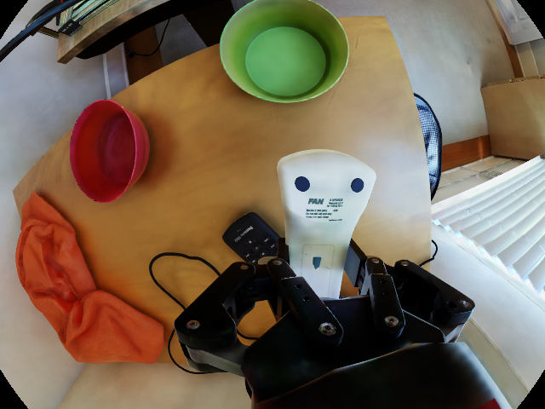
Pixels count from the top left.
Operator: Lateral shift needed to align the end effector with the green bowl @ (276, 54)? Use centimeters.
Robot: left: 2.9 cm
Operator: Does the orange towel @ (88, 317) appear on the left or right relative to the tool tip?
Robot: left
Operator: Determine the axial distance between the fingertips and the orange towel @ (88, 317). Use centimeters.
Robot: 3.0 cm
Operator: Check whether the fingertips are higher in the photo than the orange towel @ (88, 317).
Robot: yes
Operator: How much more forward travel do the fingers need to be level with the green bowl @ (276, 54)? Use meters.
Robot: 0.081 m
